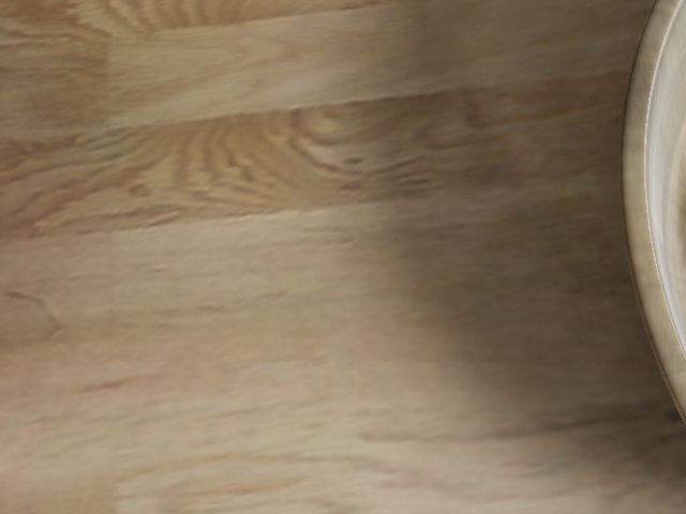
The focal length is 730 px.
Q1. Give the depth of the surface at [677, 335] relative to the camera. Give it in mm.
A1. 198 mm

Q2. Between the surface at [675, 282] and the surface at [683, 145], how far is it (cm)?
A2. 5.3 cm

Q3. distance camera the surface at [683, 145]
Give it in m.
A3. 0.260 m

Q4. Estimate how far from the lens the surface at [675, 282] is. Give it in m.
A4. 0.243 m

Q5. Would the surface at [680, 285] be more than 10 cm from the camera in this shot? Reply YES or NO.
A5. YES

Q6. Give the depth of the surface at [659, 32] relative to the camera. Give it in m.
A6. 0.221 m

